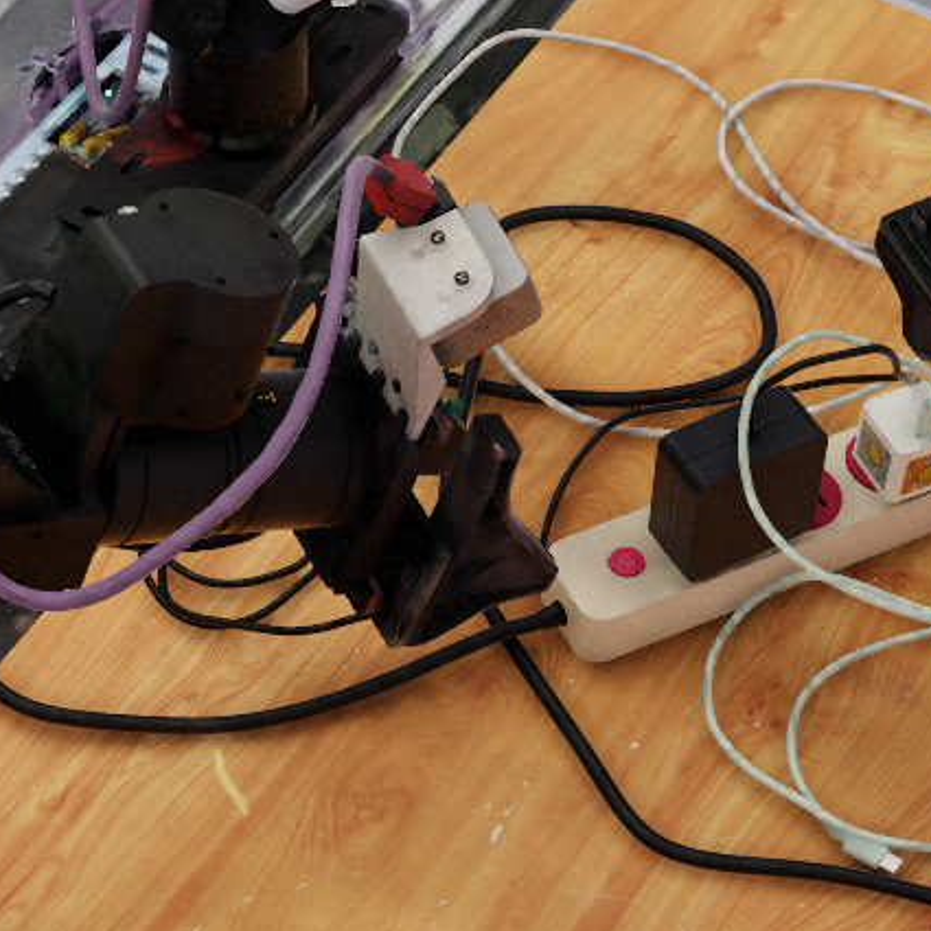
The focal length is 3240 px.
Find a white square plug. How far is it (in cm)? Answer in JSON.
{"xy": [888, 437], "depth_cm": 130.8}
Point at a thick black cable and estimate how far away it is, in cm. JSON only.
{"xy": [550, 699], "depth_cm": 129.7}
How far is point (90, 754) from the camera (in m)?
1.285
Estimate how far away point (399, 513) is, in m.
1.151
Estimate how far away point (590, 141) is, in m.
1.501
